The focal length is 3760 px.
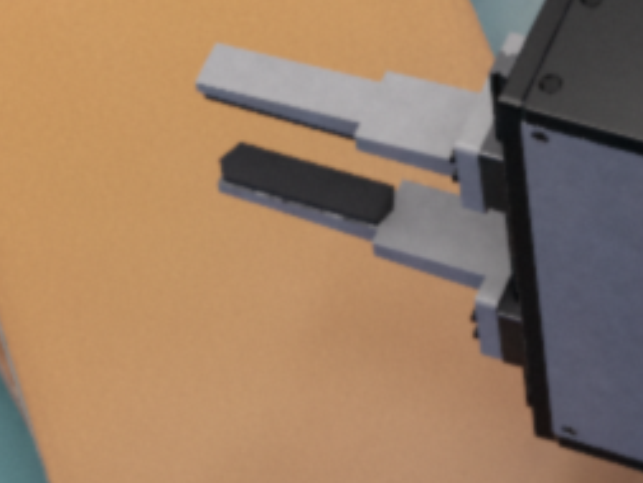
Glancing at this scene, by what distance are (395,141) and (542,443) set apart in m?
0.176

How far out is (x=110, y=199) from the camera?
1.128 metres

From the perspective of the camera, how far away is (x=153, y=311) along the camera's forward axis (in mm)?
1107

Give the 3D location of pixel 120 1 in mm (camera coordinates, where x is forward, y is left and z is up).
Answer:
(1168, 62, 75)

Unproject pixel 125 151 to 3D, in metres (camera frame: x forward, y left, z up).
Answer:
(1.138, 0.059, 0.027)

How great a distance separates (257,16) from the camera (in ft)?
3.822

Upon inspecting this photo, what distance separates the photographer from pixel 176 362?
1.097m

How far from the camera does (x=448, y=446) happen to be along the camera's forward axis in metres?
1.082

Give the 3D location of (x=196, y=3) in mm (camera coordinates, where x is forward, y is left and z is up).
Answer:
(1168, 39, 74)

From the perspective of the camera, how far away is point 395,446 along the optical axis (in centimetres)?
108.2

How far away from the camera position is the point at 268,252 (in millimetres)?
1118

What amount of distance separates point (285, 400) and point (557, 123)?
23.6 cm

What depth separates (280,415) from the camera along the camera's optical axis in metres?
1.088

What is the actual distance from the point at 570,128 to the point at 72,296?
0.893 feet

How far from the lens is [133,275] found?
43.84 inches
